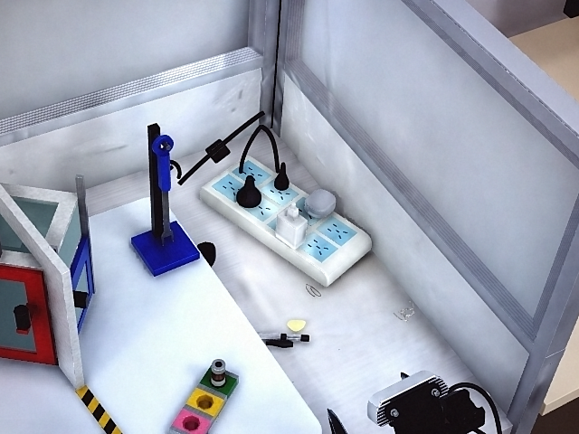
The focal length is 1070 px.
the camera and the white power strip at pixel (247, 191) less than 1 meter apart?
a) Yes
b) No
b
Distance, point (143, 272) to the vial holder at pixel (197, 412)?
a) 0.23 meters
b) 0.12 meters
a
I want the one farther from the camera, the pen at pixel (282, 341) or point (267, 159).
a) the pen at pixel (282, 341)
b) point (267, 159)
b
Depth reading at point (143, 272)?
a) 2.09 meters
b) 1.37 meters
b
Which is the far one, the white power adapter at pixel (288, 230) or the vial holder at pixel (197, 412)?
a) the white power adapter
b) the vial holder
a
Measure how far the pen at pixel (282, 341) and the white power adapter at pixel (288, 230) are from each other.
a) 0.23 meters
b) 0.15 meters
b
